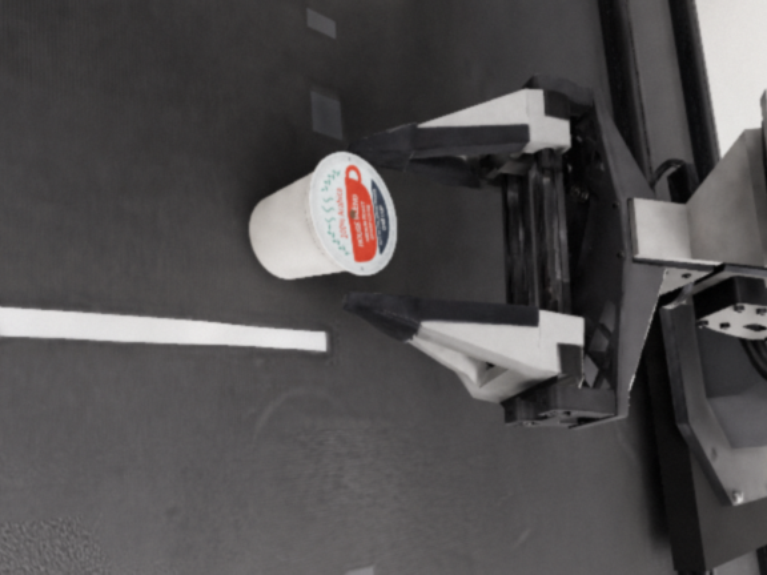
Question: Grasp planning: width of the white coffee capsule at (296,217)? Roughly is fine.
Answer: 6 cm

Question: Looking at this photo, what's the depth of the white coffee capsule at (296,217)? Roughly is fine.
Answer: 32 cm

